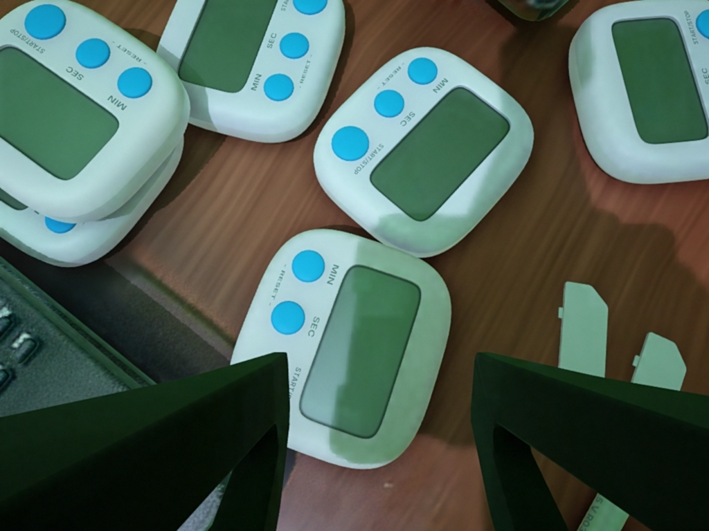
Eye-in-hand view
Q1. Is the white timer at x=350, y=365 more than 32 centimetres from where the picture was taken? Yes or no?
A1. No.

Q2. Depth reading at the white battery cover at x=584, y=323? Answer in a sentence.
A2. The white battery cover at x=584, y=323 appears at a camera distance of 18.5 centimetres.

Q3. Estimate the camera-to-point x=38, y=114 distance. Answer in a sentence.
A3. The camera sees point x=38, y=114 at a depth of 16.4 centimetres.

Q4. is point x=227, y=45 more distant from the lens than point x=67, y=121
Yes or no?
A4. Yes.

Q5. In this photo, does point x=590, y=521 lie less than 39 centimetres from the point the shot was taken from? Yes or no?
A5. Yes.

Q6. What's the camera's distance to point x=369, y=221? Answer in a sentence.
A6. Point x=369, y=221 lies at roughly 17.8 centimetres from the camera.

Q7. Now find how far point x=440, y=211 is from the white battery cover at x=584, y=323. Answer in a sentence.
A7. The Euclidean distance from the white battery cover at x=584, y=323 to point x=440, y=211 measures 6.7 centimetres.

